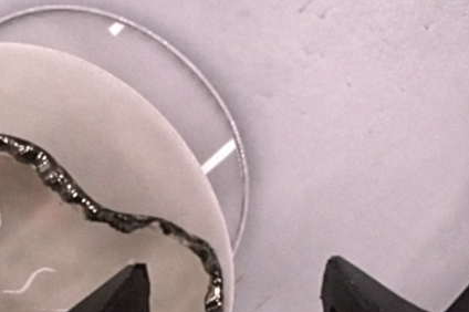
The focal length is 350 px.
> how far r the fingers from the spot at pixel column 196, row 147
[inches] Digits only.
2.8
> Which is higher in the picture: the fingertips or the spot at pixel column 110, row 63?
the spot at pixel column 110, row 63
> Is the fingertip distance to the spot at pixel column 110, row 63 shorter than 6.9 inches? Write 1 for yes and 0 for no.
1
